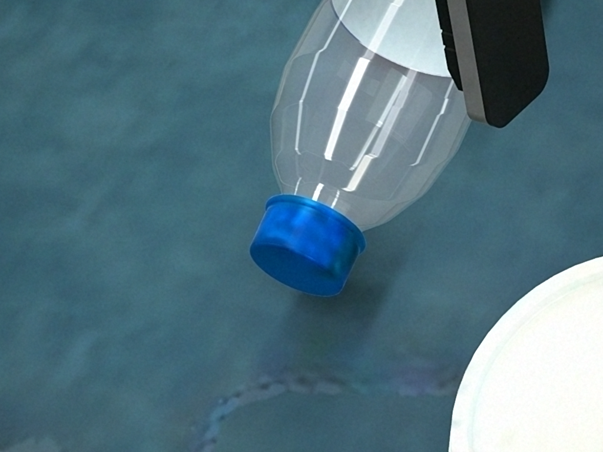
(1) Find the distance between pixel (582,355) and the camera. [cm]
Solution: 37.6 centimetres
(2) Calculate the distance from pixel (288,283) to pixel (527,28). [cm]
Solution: 17.7 centimetres
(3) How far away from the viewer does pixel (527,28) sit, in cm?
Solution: 38.2 centimetres
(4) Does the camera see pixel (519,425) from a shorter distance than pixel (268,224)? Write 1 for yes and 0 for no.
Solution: 1
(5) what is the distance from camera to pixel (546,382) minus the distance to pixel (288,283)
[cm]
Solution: -16.4 centimetres
